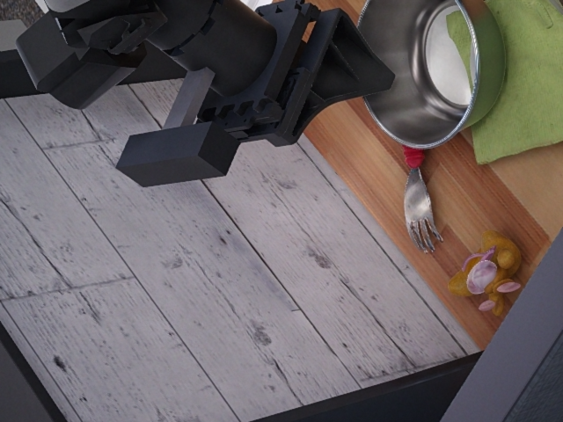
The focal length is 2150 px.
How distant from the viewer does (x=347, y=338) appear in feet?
4.714

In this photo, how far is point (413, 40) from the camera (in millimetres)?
1479

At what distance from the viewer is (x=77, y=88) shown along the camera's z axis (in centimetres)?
138.3

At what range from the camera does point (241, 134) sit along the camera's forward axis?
1.394 m

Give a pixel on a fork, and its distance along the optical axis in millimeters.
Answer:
(414, 184), 1497 millimeters

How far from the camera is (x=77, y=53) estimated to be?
1.348 m

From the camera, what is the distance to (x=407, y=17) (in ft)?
4.824

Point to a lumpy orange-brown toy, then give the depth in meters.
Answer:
[494, 247], 1.418 meters

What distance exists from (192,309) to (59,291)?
92 mm

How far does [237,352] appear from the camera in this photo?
1.380 metres

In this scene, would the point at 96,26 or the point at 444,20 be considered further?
the point at 444,20

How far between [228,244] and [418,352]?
0.148m

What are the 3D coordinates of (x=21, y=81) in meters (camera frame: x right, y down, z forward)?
(-0.180, -0.090, 1.483)

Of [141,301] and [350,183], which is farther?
[350,183]

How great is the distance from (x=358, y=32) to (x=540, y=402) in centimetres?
36.4

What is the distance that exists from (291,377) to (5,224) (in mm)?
209

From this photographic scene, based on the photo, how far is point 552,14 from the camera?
138.8cm

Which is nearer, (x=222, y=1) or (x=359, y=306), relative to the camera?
(x=222, y=1)

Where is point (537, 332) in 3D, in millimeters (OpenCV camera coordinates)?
(133, 63, 1111)
